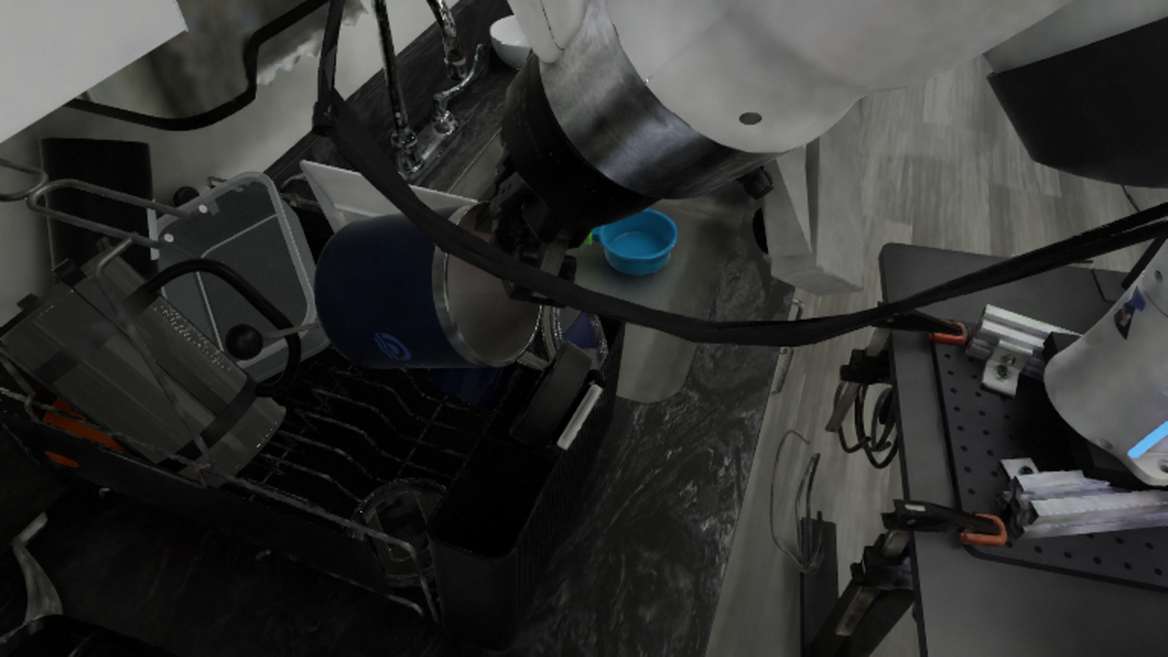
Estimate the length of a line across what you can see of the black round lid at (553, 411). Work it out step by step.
Physical span: about 7.6 cm
Edges: (533, 446), (588, 354)
Apparent span = sqrt((588 - 533)^2 + (446 - 354)^2) = 107 px
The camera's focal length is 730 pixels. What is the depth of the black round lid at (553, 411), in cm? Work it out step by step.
Distance = focal length * physical span / apparent span = 730 * 7.6 / 107 = 51.9 cm
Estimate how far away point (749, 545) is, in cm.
157.4
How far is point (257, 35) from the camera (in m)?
0.514
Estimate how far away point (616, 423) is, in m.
0.731
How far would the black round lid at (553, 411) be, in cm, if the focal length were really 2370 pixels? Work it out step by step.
Distance = focal length * physical span / apparent span = 2370 * 7.6 / 107 = 168.3 cm
